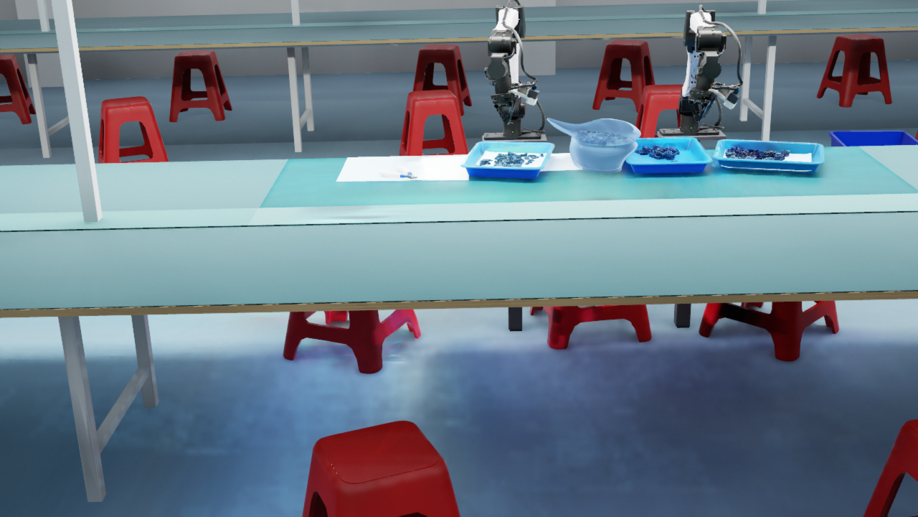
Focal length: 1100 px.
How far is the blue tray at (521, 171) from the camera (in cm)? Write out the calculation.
Real size ≈ 26.4 cm
Edge pixels: (464, 158), (547, 160)
Apparent size = √((547 − 464)² + (160 − 158)²) = 83 px
Distance from the camera = focal length × real size / apparent size = 1100 × 26.4 / 83 = 349.9 cm
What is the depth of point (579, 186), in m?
3.29
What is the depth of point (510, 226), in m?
2.94
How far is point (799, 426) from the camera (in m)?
3.35
